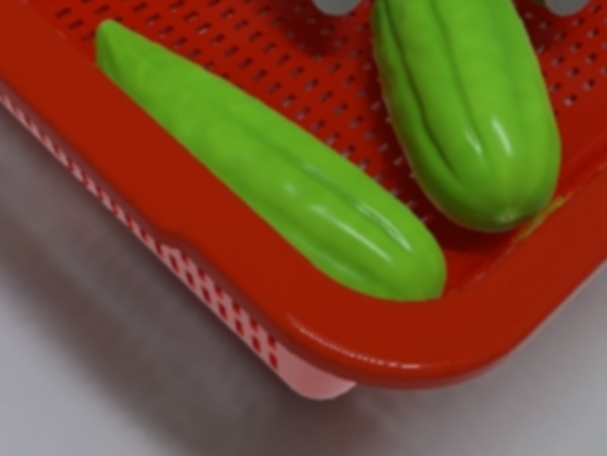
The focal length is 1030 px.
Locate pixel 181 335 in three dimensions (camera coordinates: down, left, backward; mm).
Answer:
(32, 37, -310)

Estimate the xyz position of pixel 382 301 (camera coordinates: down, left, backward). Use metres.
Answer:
(0.014, -0.015, -0.200)

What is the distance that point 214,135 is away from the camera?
28.6cm

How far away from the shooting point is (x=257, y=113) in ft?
0.961

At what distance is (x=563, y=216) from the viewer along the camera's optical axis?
21.8 cm

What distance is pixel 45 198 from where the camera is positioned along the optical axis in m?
0.329

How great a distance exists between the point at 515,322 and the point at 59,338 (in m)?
0.152

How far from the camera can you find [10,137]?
34.0 centimetres

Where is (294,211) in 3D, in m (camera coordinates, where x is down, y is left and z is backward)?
(-0.004, 0.003, -0.276)

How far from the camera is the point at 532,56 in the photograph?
0.330 metres

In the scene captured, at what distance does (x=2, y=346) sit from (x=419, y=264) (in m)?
0.124

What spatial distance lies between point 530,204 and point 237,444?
4.46 inches

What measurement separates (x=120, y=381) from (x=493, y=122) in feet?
0.438

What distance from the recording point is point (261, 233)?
8.04 inches

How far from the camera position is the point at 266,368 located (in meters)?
0.308

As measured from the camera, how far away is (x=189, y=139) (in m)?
0.288
